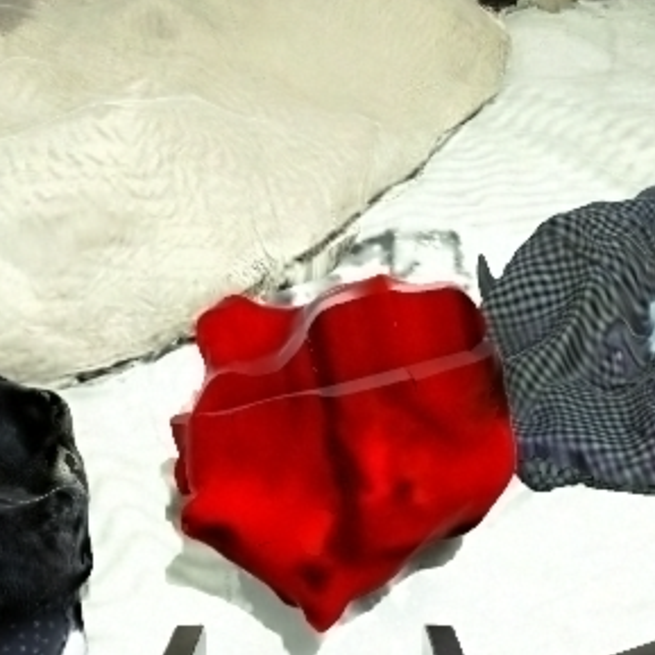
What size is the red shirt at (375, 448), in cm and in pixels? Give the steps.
Physical size ≈ 17.7 cm
Edge pixels: (175, 479), (511, 428)
Apparent size = √((511 - 175)² + (479 - 428)²) = 340 px
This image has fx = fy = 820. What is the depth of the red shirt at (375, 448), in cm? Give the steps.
Distance = focal length · physical size / apparent size = 820 · 17.7 / 340 = 42.7 cm
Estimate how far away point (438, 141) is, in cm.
83.6
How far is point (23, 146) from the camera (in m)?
0.543
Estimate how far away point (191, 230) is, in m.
0.548
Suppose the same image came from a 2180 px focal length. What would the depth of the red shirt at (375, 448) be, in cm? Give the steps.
Distance = focal length · physical size / apparent size = 2180 · 17.7 / 340 = 113.5 cm
